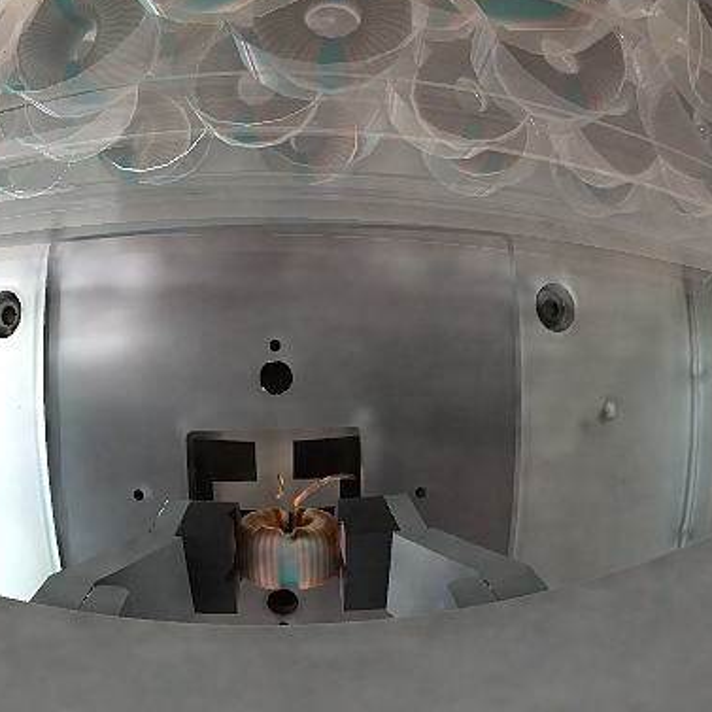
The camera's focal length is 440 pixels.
which farther the untrimmed coil at (289, 548) vs pixel (590, 641) ... The untrimmed coil at (289, 548)
farthest of pixel (414, 520) and pixel (656, 573) ... Pixel (414, 520)
farther one between pixel (423, 527) and pixel (167, 637) ... Pixel (423, 527)
pixel (416, 576)–the untrimmed coil at (289, 548) distance ... 23 millimeters
